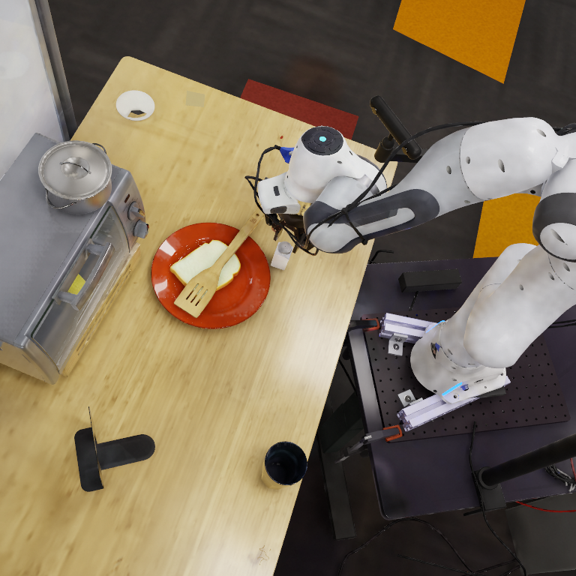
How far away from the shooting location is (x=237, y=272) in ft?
4.680

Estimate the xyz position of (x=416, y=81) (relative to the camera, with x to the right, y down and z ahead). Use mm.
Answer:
(582, -935, 2943)

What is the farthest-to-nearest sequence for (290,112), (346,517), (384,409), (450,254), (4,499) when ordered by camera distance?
(290,112)
(450,254)
(346,517)
(384,409)
(4,499)

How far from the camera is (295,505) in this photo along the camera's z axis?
2.058m

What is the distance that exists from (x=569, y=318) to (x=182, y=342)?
0.987 m

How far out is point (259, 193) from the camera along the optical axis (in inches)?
47.73

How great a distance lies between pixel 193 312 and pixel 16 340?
397 mm

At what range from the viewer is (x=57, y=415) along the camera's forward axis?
4.099 feet

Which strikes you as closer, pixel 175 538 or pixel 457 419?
pixel 175 538

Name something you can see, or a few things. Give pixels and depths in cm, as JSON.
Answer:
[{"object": "black bookend", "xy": [100, 460], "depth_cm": 122.7}, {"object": "silver pot lid", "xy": [74, 172], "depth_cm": 113.8}, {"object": "wooden spatula", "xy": [207, 276], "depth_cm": 139.9}, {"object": "white bread slice", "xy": [199, 256], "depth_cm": 142.1}, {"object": "black cup", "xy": [282, 456], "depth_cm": 123.5}]

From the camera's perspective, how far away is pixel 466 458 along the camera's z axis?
4.763 ft

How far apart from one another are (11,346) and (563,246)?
0.853 metres

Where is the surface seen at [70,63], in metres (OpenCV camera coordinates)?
(-0.894, -0.922, 2.671)

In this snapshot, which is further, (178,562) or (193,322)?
(193,322)

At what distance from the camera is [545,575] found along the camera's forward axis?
208.9 cm

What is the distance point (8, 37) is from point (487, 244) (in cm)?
193.7

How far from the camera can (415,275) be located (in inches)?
62.69

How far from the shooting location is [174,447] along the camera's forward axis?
126.2 cm
